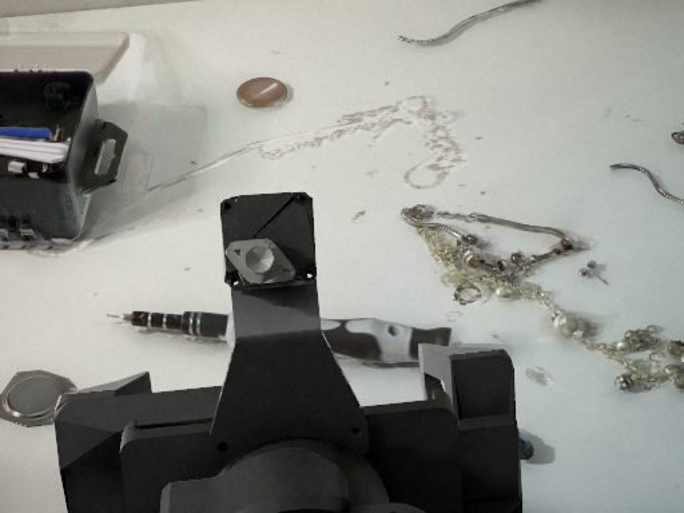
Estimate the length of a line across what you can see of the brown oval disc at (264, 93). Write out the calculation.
Real size ~ 2.8 cm
Endpoints: (236, 93), (287, 93)
Size in the image = 287 - 236 = 51 px
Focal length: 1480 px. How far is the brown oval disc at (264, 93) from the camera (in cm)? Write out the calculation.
Distance = focal length * real size / size in the image = 1480 * 2.8 / 51 = 81.3 cm
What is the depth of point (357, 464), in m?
0.440
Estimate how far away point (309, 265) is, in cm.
41.3
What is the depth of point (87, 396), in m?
0.468
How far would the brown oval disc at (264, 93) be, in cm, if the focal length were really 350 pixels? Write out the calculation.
Distance = focal length * real size / size in the image = 350 * 2.8 / 51 = 19.2 cm
